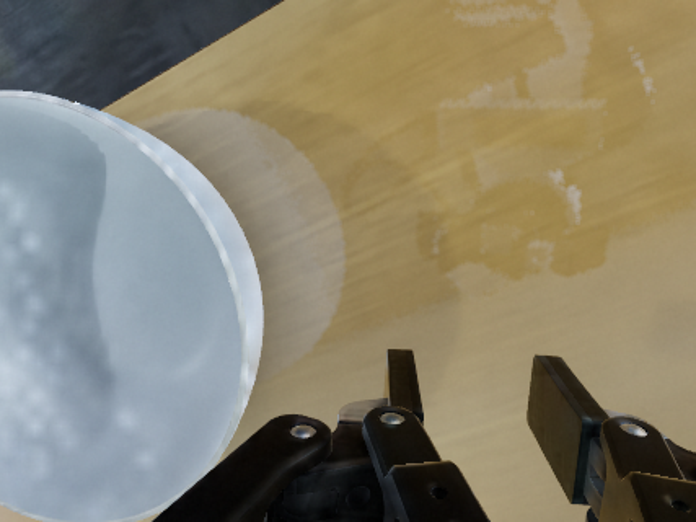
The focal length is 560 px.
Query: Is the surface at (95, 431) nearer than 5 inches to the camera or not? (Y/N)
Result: N
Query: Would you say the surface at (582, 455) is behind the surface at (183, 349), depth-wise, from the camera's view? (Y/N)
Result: N
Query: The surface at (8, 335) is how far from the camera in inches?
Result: Maybe 11.3 inches.
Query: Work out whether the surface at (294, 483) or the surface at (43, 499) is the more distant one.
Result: That would be the surface at (43, 499).
